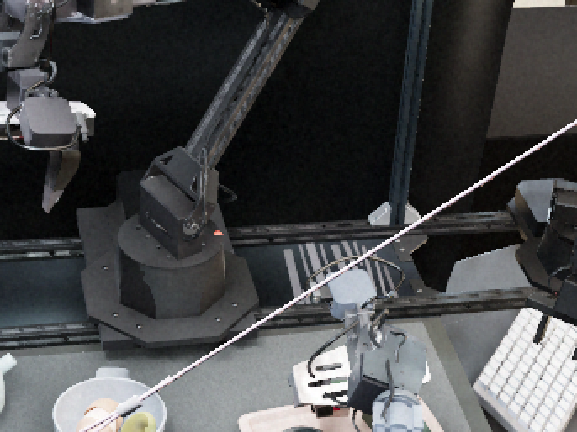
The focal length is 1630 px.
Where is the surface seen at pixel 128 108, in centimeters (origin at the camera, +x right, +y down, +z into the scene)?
(-19.9, -13.4, 204.0)

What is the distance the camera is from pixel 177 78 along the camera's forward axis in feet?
6.653

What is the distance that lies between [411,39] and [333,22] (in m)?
0.100

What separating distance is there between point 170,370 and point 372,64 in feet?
1.493

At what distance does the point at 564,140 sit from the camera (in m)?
3.226

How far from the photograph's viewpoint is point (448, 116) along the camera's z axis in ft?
6.895

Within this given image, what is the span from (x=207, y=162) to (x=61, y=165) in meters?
0.231

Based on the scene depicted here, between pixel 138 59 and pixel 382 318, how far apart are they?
54.9 cm

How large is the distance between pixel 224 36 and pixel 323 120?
17.2 cm

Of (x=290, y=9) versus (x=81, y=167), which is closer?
(x=290, y=9)

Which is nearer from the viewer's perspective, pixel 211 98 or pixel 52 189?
pixel 52 189

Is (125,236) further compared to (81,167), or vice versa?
(81,167)

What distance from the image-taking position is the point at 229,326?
1.912 meters

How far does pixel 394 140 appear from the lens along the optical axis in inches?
82.51

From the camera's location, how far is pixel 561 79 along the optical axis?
3403 mm

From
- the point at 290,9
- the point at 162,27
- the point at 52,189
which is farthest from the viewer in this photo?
the point at 162,27

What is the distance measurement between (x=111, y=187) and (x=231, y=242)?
17.5 centimetres

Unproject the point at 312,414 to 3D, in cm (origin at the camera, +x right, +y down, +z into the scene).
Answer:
(2.7, 22.5, 184.8)

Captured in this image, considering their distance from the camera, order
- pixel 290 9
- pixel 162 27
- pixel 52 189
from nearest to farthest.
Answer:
pixel 52 189 → pixel 290 9 → pixel 162 27

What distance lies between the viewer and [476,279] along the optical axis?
2.521m

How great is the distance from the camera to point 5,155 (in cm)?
200.5

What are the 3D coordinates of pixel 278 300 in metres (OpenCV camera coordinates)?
(-0.013, 0.104, 2.025)

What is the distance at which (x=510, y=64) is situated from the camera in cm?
343.9
